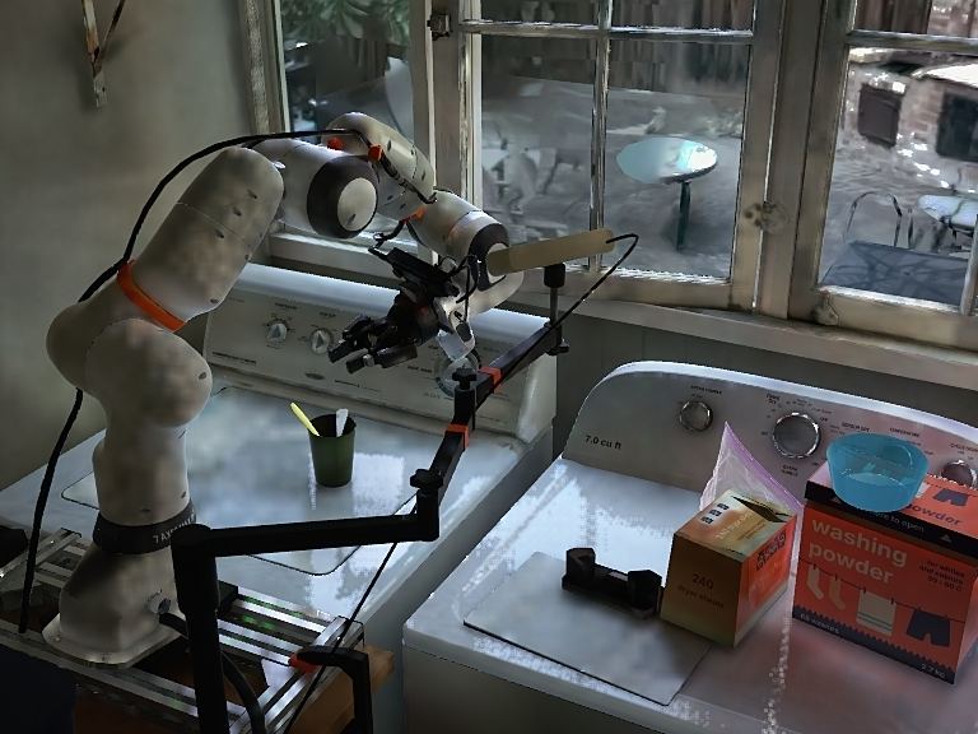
### Width of the dryer knob at pixel [792, 436] please.
[a] 0.07 metres
[b] 0.11 metres
[c] 0.05 metres
[d] 0.16 metres
a

### Estimate the blue container at pixel [867, 486]'s real width, not how big it looks in the image.
[a] 0.12 metres
[b] 0.06 metres
[c] 0.22 metres
a

